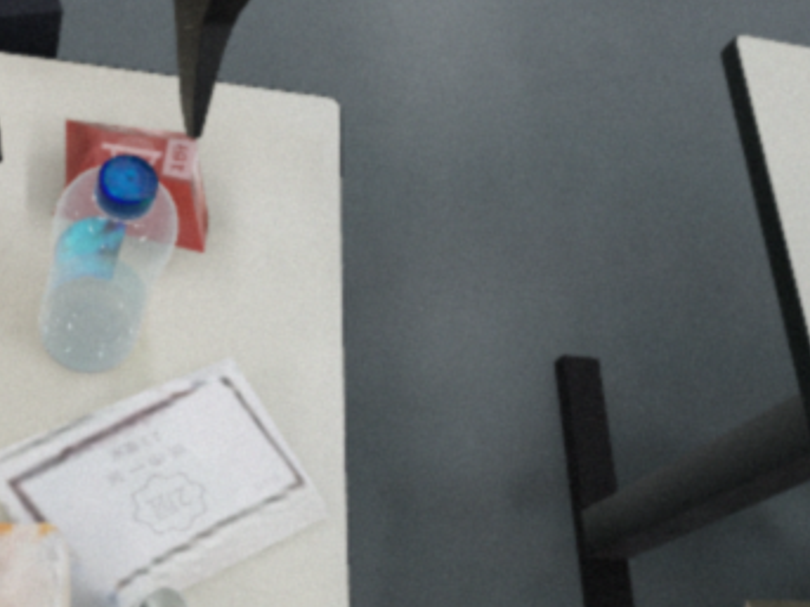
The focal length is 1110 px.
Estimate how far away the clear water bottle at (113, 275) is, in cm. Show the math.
True size ≈ 6.0 cm
Edge pixels: (51, 259), (155, 287)
Size in the image = √((155 - 51)² + (287 - 259)²) = 108 px
Depth = focal length × true size / size in the image = 1110 × 6.0 / 108 = 61.7 cm
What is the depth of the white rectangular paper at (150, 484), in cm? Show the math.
True size ≈ 12.4 cm
Edge pixels: (111, 406), (199, 580)
Size in the image = √((199 - 111)² + (580 - 406)²) = 195 px
Depth = focal length × true size / size in the image = 1110 × 12.4 / 195 = 70.6 cm
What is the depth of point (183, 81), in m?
0.517
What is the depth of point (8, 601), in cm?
60.2
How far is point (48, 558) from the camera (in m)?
0.615
